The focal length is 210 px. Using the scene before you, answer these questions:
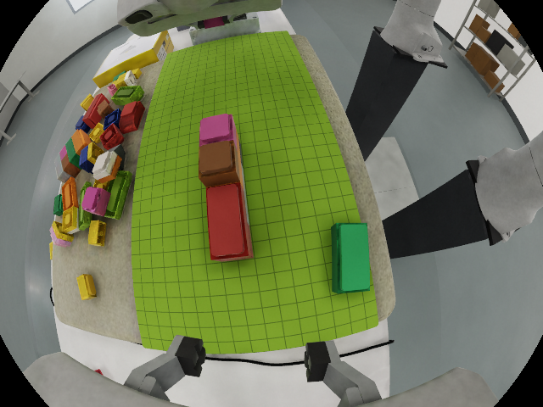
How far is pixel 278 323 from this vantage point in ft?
0.562

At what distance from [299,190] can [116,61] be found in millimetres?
508

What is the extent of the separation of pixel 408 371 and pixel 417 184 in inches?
43.25

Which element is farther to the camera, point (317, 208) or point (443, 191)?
point (443, 191)

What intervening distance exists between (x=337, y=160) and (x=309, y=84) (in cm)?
13.1

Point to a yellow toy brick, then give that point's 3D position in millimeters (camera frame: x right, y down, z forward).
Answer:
[99, 235], at (-223, 41, 203)

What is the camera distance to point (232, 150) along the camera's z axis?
16.8 cm

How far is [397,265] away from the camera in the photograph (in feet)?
2.933

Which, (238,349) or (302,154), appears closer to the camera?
(238,349)

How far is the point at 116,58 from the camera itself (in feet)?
1.016

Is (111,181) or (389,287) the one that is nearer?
(389,287)

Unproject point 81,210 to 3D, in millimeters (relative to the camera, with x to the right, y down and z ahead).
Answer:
(-267, 10, 206)

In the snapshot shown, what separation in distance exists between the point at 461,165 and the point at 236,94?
1.662 meters

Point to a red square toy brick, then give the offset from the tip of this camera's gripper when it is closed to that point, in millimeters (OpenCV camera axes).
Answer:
(112, 136), offset (-231, -182, 144)

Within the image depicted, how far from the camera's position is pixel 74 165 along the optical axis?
231 millimetres

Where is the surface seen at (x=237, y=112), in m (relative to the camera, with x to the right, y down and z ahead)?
(-0.044, -0.117, 0.247)

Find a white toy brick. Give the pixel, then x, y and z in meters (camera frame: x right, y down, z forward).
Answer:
(109, 171), at (-0.198, -0.039, 0.197)

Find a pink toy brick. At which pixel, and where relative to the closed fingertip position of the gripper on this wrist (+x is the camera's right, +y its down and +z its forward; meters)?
(101, 200), offset (-0.202, -0.083, 0.103)

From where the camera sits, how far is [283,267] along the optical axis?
0.616 feet

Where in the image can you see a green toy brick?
[346,259]

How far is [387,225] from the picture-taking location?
62.9 cm

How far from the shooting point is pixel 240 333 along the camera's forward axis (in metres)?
0.169
